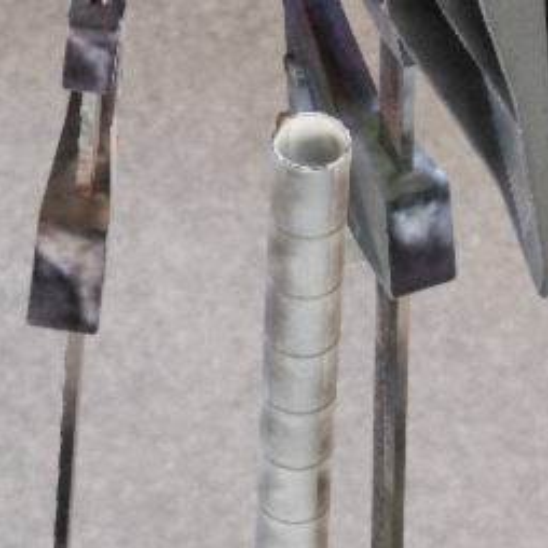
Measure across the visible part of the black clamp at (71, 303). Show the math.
Real size ≈ 2.3 cm
Opposite edges: (28, 298), (100, 307)
Size in the image = √((100 - 28)² + (307 - 298)²) = 73 px
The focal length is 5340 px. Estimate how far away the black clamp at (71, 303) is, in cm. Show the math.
Depth = focal length × real size / size in the image = 5340 × 2.3 / 73 = 168.2 cm
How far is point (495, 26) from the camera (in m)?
1.074
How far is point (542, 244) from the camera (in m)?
1.088
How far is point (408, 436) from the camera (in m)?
2.530
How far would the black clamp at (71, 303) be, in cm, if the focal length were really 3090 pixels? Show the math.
Depth = focal length × real size / size in the image = 3090 × 2.3 / 73 = 97.4 cm
